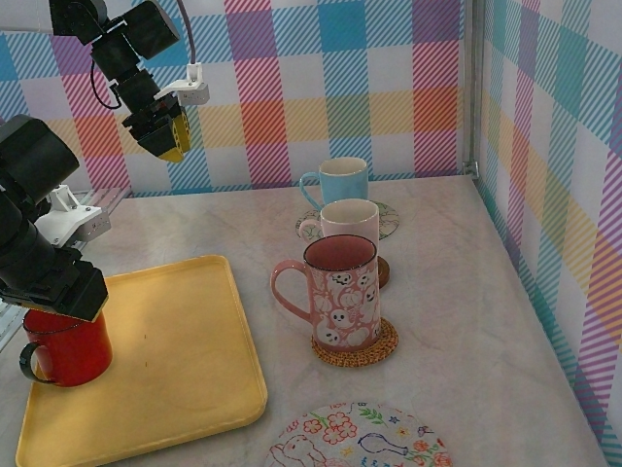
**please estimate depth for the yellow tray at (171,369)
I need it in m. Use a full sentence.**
The yellow tray at (171,369) appears at a camera distance of 0.74 metres.

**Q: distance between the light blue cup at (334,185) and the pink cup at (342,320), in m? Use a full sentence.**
The estimated distance from the pink cup at (342,320) to the light blue cup at (334,185) is 0.33 metres.

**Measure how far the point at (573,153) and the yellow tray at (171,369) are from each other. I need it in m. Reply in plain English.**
Straight-line distance, the point at (573,153) to the yellow tray at (171,369): 0.54 metres.

